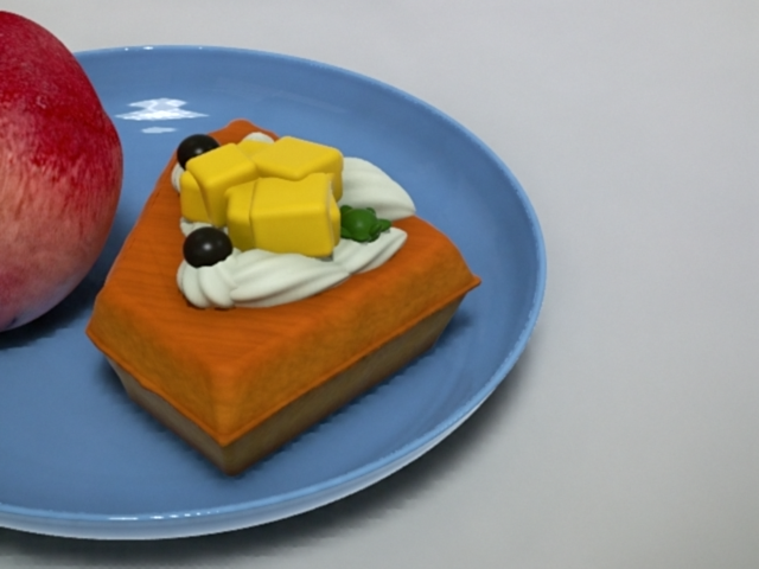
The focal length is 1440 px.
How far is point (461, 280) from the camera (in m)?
0.354
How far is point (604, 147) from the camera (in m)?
0.463
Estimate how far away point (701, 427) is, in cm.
36.0
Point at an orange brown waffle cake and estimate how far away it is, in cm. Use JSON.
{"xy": [280, 341], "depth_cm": 31.9}
